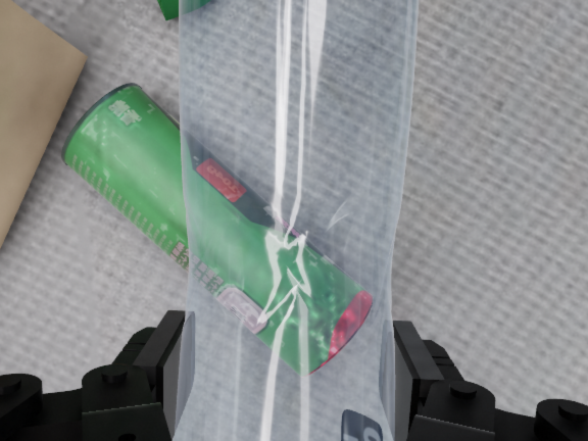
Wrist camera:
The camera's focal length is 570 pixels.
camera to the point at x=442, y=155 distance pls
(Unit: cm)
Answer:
39.4 cm
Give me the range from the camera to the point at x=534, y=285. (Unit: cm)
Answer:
39.6 cm
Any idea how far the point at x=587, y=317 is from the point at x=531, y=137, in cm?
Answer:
13.0 cm
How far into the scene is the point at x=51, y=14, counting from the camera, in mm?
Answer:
389 mm
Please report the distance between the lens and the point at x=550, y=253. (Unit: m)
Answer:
0.396 m
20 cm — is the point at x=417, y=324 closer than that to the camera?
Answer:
no
